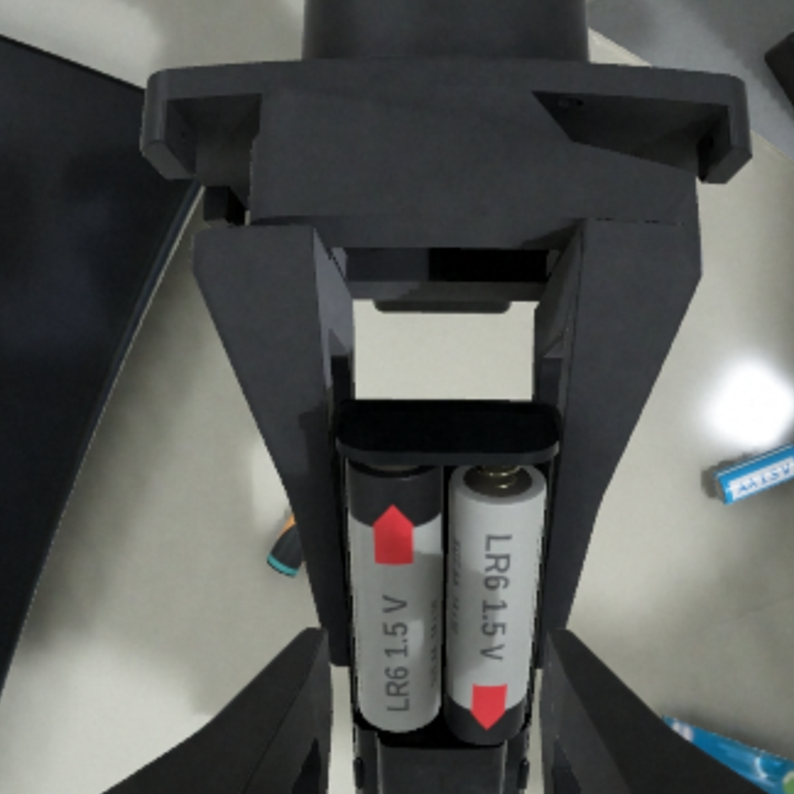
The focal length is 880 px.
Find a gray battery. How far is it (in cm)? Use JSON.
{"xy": [476, 528], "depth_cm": 12.4}
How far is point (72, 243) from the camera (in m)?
0.31
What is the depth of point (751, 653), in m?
0.36
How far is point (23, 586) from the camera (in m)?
0.33
